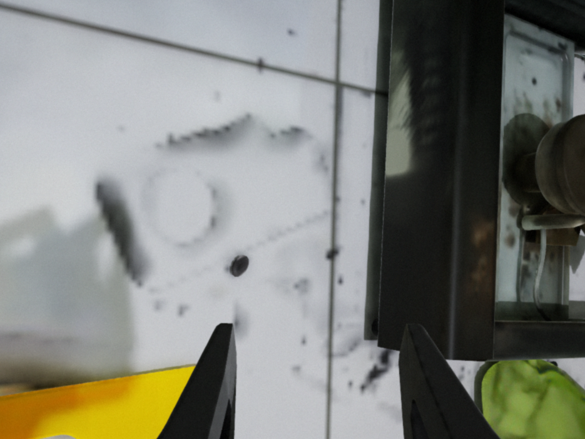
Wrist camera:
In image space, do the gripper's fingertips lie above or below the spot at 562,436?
above
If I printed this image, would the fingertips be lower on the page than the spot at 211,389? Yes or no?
no
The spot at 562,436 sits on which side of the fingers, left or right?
right
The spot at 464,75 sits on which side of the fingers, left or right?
right
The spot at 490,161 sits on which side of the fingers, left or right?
right
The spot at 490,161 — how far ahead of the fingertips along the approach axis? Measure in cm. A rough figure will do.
approximately 20 cm
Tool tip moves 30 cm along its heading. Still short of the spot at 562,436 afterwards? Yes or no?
no
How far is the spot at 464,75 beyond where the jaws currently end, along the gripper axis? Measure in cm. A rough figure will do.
approximately 23 cm
